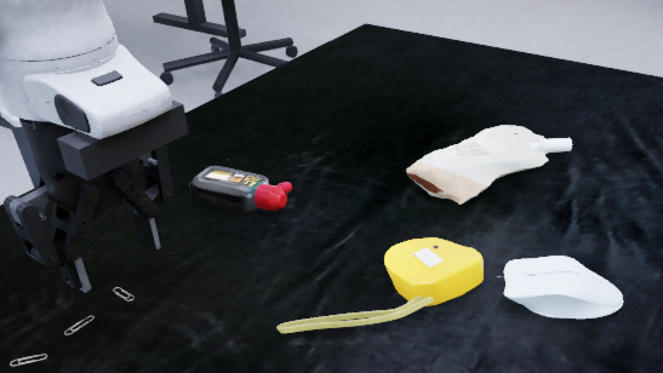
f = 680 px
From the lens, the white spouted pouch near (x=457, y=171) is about 76.2 centimetres away.
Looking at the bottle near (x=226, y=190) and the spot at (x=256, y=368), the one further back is the bottle near (x=226, y=190).
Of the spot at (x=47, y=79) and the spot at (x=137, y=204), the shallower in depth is the spot at (x=47, y=79).
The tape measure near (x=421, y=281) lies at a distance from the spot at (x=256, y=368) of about 15.8 centimetres.
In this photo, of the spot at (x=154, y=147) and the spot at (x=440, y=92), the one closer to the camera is the spot at (x=154, y=147).
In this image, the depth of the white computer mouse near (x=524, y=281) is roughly 59.3 centimetres.
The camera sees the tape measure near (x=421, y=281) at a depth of 59.5 centimetres.
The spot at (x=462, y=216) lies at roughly 73.8 centimetres from the camera.
